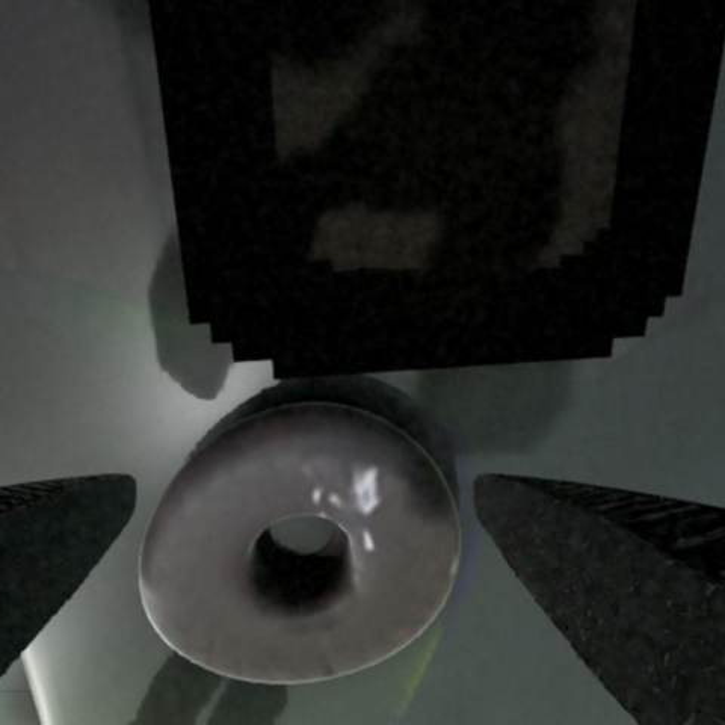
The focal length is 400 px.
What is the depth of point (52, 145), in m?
0.128
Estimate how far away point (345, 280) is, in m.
0.243
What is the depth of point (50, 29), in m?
0.119
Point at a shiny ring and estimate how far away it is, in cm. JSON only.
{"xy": [266, 459], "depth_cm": 12.8}
